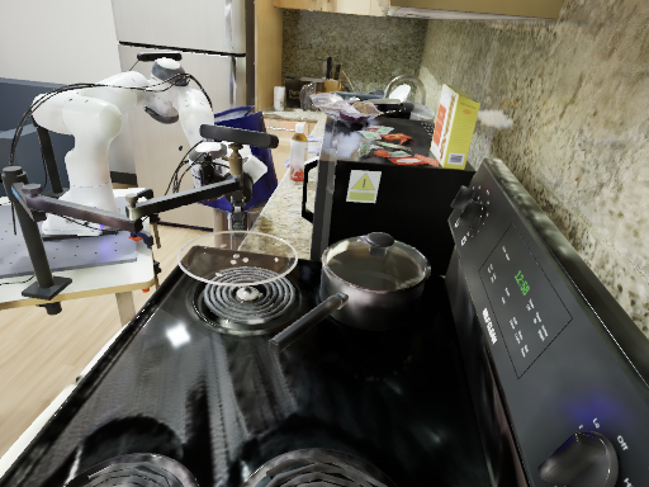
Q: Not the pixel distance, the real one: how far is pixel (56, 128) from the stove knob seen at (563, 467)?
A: About 1347 millimetres
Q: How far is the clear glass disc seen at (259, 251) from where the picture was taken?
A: About 959 millimetres
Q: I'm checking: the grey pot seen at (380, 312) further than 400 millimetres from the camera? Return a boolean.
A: True
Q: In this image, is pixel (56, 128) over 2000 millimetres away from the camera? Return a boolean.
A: False
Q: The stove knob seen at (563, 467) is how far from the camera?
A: About 309 millimetres
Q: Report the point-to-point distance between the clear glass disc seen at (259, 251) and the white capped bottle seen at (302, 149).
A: About 653 millimetres
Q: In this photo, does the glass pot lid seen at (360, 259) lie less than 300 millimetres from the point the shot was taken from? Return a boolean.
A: False
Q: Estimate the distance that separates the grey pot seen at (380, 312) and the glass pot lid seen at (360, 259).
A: About 103 millimetres
